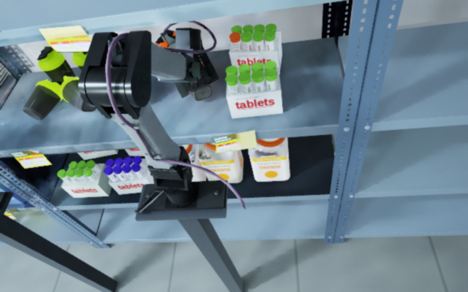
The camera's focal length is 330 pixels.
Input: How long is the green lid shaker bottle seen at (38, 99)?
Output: 0.111 metres
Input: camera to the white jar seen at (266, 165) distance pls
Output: 1.163 metres
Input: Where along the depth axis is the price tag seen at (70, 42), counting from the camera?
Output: 0.693 metres
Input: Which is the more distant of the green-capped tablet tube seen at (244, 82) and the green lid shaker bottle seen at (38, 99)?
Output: the green lid shaker bottle
